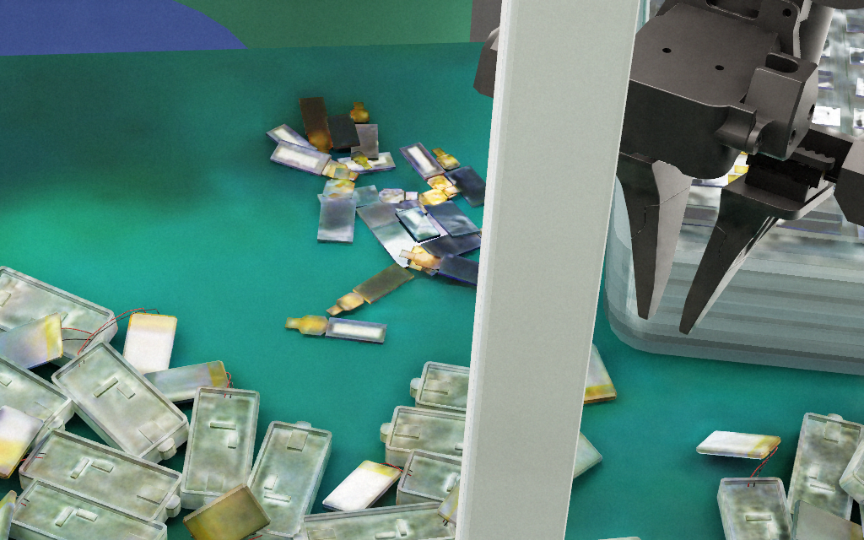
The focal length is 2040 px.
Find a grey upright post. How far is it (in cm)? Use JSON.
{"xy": [554, 261], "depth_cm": 64.6}
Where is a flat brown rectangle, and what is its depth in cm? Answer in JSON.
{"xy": [386, 283], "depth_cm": 91.8}
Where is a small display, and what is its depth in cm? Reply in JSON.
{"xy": [410, 222], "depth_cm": 94.7}
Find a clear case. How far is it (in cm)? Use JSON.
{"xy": [98, 392], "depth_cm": 84.1}
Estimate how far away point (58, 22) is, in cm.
148.9
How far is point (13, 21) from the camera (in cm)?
148.7
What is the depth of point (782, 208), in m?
0.747
